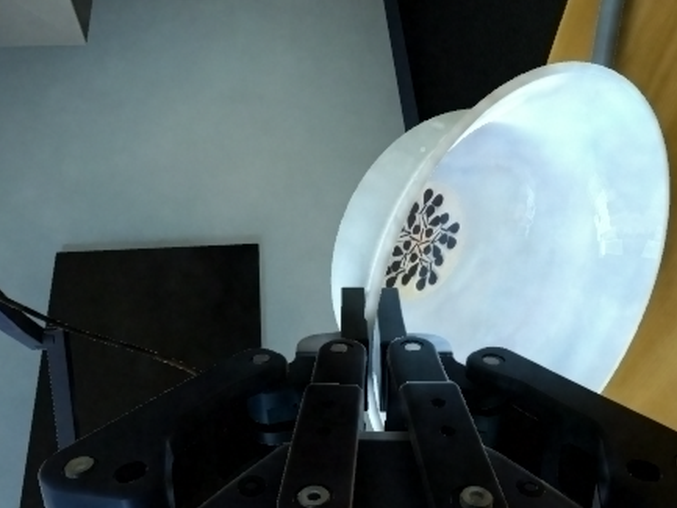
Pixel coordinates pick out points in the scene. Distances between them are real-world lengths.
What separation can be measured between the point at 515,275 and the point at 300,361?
0.151 meters

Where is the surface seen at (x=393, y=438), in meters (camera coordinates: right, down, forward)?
(0.011, 0.037, 0.133)

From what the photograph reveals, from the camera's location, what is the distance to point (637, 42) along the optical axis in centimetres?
29.1

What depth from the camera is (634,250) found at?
263mm

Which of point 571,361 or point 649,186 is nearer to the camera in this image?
point 649,186

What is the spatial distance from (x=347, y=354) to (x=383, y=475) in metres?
0.042

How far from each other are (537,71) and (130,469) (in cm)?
14.7

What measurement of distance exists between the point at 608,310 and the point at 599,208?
4.2 cm

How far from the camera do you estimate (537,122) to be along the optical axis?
0.232m

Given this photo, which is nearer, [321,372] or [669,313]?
[321,372]

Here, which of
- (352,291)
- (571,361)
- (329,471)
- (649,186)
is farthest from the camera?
(571,361)

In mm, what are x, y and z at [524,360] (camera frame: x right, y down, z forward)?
(44, 25, 155)

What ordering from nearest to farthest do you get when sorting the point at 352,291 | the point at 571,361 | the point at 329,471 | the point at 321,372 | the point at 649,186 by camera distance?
the point at 329,471, the point at 321,372, the point at 352,291, the point at 649,186, the point at 571,361

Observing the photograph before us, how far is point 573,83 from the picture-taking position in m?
0.207

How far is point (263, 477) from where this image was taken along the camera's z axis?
121 mm

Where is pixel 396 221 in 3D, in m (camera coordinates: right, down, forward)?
(0.015, -0.009, 0.176)

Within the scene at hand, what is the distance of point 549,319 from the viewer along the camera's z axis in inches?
10.89

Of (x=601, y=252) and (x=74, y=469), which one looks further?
(x=601, y=252)

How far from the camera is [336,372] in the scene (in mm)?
151

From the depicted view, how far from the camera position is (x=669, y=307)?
0.273m

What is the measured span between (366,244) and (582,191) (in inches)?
4.02

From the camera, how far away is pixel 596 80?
0.209 m
